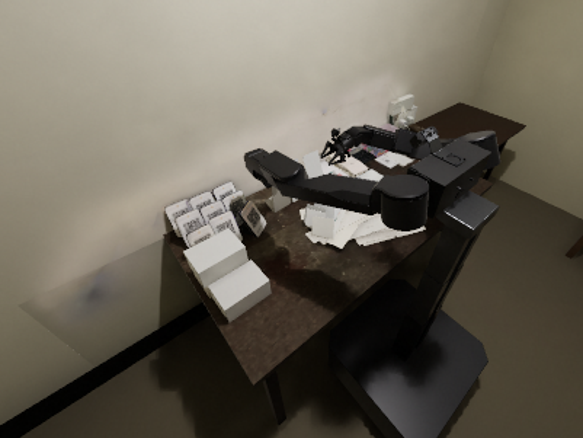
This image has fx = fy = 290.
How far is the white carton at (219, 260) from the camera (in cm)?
104.7
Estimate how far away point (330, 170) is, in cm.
171.0
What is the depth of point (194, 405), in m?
1.44
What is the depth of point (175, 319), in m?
1.62
